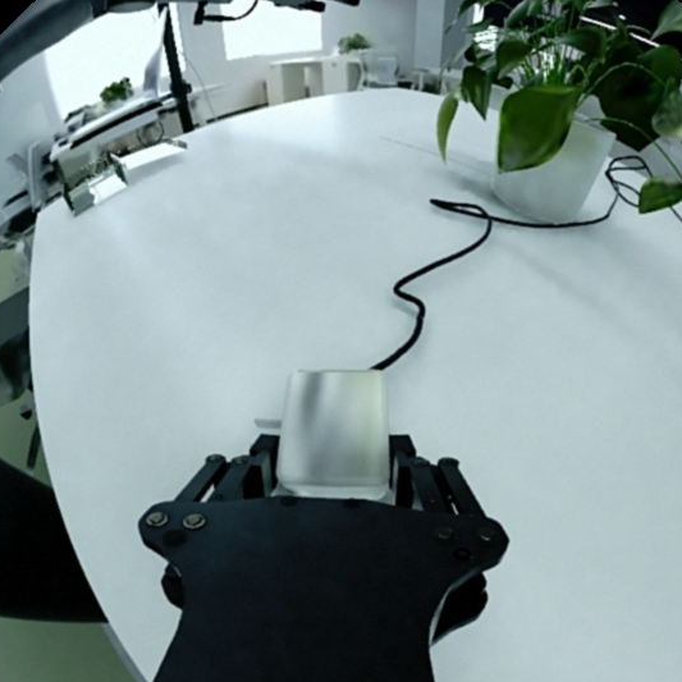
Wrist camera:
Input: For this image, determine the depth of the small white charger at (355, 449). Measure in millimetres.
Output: Roughly 127 millimetres.
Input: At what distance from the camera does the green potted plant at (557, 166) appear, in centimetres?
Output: Around 25.6 centimetres.
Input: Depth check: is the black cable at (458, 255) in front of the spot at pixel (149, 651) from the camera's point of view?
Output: Nope.
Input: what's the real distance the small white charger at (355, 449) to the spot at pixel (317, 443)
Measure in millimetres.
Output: About 15 millimetres apart.
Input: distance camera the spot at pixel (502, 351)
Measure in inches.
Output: The spot at pixel (502, 351) sits about 7.9 inches away.
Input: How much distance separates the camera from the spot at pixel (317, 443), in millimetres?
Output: 129 millimetres from the camera.
